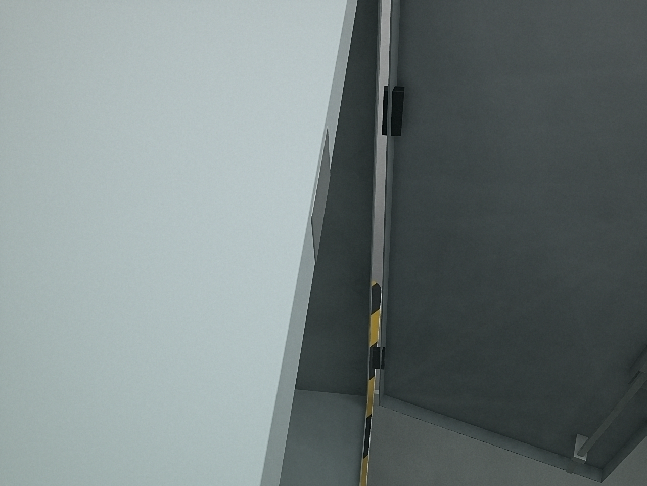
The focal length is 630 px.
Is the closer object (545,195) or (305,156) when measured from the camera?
(305,156)

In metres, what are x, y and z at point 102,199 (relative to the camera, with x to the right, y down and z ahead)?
(-0.053, -0.010, 0.150)

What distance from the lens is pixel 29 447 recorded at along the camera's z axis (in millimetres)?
114

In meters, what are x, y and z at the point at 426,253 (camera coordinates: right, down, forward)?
(0.108, 0.011, 0.661)

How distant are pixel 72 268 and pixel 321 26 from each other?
0.103 m

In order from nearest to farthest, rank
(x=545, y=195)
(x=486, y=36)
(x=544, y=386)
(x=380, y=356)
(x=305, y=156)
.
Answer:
(x=305, y=156)
(x=486, y=36)
(x=545, y=195)
(x=544, y=386)
(x=380, y=356)

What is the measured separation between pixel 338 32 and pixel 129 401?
12.2 cm

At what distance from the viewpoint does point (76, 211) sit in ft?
0.487

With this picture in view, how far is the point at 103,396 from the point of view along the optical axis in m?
0.119

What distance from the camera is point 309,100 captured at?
0.555ft

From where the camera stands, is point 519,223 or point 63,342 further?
point 519,223

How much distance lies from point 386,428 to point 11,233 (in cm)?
169.0

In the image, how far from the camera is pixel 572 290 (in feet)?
2.031

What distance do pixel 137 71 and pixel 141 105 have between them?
0.050ft

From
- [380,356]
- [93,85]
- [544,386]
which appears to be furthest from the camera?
[380,356]

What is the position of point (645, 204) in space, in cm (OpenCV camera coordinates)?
(25.8, -3.1, 50.7)

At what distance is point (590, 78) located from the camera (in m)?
0.442

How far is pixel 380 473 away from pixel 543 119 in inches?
54.05

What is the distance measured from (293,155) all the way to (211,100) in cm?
3.2

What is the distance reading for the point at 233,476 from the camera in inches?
4.30

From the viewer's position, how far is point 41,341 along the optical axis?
127 mm

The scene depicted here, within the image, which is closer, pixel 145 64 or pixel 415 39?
pixel 145 64

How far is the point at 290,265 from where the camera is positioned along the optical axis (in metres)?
0.136
